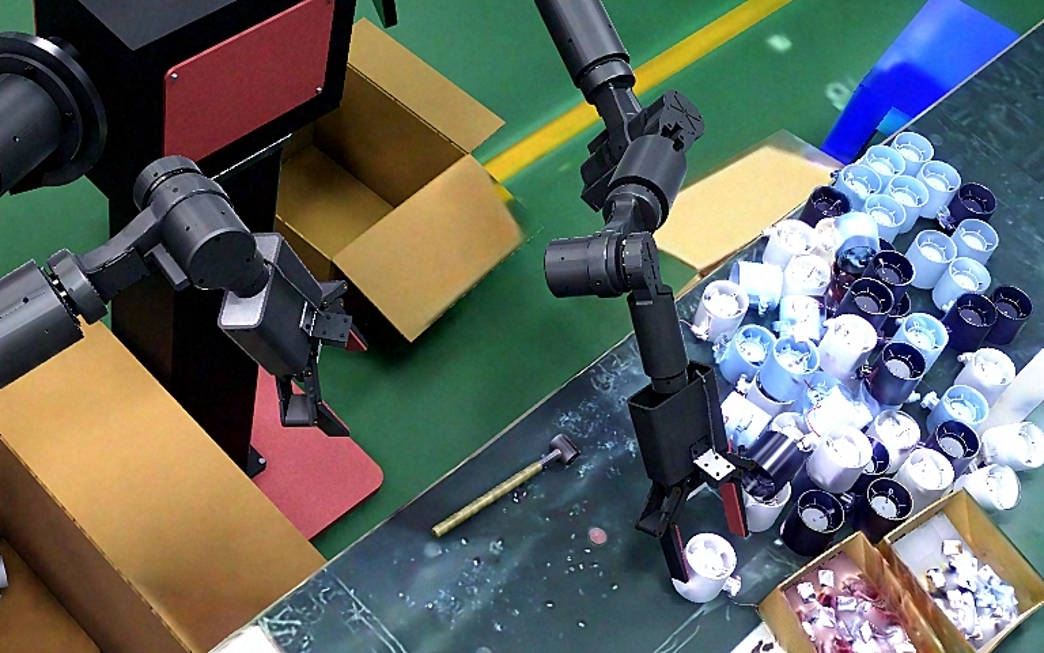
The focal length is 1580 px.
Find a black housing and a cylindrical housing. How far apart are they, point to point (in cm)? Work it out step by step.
Black housing: pixel (806, 523), depth: about 177.1 cm
Cylindrical housing: pixel (846, 246), depth: about 194.6 cm
Offset across the image: about 32.9 cm
Depth offset = 194.6 - 177.1 = 17.5 cm
Distance = sqrt(offset across the image^2 + depth offset^2) = sqrt(32.9^2 + 17.5^2) = 37.3 cm
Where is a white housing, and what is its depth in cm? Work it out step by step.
Position in the image: (847, 346)
Opposite edges: (840, 379), (852, 314)
Size in pixels = sqrt((852 - 840)^2 + (379 - 314)^2) = 66 px
Physical size: about 7.8 cm
Depth = focal length * physical size / size in pixels = 1580 * 7.8 / 66 = 186.7 cm
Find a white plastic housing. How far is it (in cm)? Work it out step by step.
Position in the image: (714, 573)
Opposite edges: (714, 598), (719, 536)
Size in pixels = sqrt((719 - 714)^2 + (598 - 536)^2) = 62 px
Physical size: about 6.9 cm
Depth = focal length * physical size / size in pixels = 1580 * 6.9 / 62 = 175.8 cm
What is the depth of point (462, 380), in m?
2.724
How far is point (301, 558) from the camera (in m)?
2.022
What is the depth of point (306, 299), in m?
1.411
